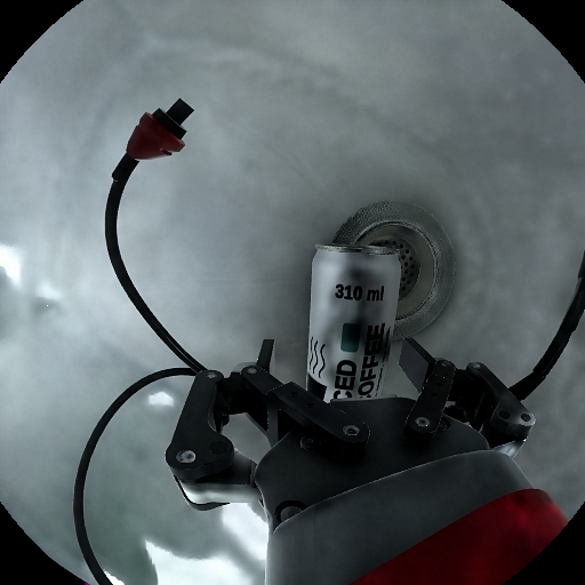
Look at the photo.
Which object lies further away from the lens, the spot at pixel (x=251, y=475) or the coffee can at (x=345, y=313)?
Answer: The coffee can at (x=345, y=313)
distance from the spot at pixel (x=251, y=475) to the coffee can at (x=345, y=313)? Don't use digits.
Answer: Ninety-six millimetres
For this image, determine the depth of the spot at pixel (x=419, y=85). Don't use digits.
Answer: Ninety-six millimetres
